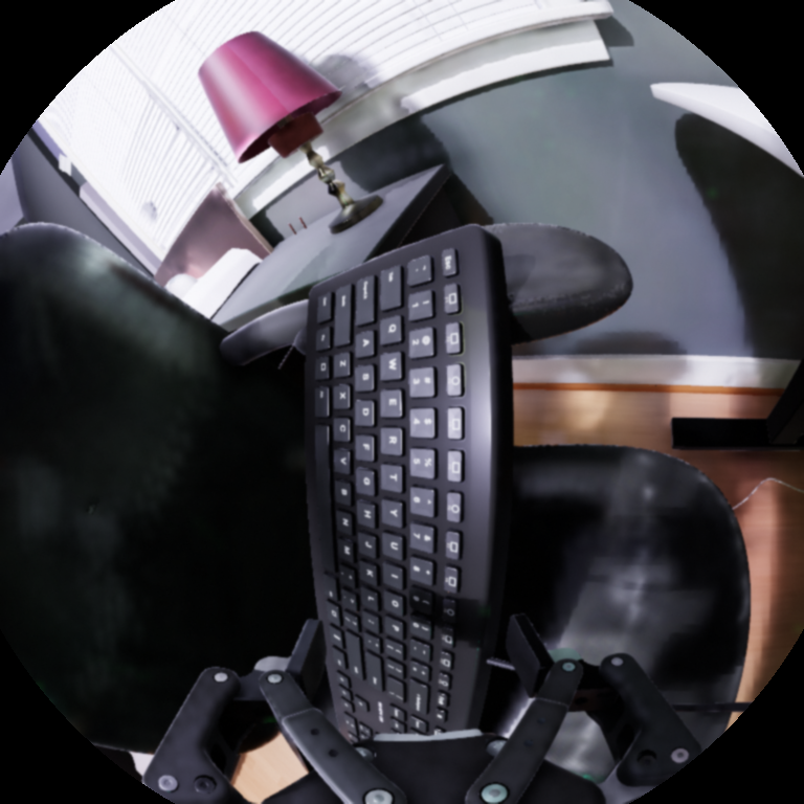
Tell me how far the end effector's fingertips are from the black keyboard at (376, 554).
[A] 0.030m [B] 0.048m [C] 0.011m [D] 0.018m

B

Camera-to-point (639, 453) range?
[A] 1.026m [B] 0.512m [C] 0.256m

C

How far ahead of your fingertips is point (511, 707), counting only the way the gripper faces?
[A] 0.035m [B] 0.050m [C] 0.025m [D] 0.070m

B

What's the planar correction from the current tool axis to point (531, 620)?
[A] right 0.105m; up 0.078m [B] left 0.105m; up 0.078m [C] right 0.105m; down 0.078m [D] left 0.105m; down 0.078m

C

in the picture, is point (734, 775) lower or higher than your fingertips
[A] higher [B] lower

B

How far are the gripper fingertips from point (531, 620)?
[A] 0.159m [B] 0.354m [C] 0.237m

A

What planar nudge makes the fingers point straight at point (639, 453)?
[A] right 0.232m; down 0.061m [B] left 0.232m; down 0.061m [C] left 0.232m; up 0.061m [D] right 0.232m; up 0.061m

D

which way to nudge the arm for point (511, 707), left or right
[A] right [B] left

A

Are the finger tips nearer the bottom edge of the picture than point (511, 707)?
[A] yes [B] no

B

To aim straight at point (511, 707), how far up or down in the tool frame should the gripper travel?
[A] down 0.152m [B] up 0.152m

A

